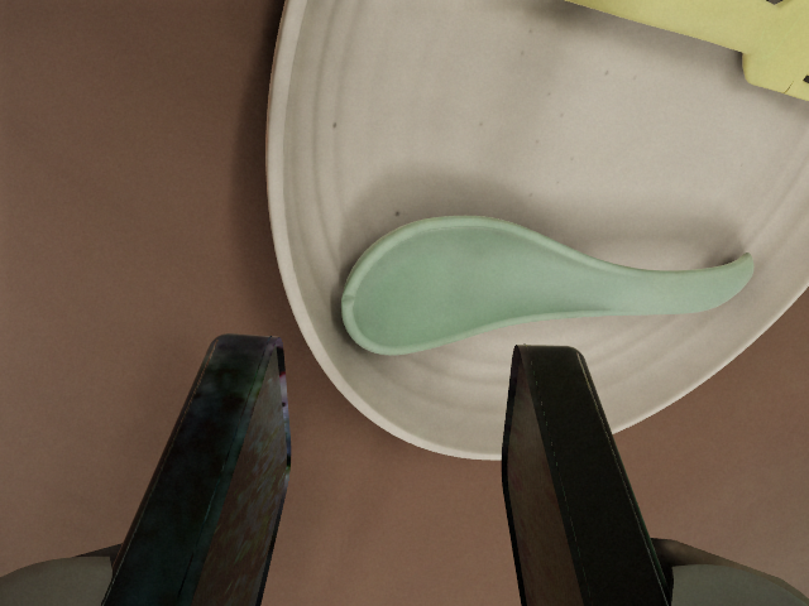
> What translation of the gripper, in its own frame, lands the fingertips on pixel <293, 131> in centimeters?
2.1 cm left, 1.7 cm up, 6.0 cm forward.
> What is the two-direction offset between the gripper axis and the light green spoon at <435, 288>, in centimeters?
0.8 cm right, 3.1 cm down.
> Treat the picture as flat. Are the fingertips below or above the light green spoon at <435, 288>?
Below.
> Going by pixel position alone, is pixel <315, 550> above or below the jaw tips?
Below.
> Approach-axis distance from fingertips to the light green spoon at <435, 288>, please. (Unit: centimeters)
8.4 cm.
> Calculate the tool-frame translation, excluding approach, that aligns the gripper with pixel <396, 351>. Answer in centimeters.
0.2 cm left, 3.9 cm down.
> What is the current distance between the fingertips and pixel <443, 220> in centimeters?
7.3 cm.
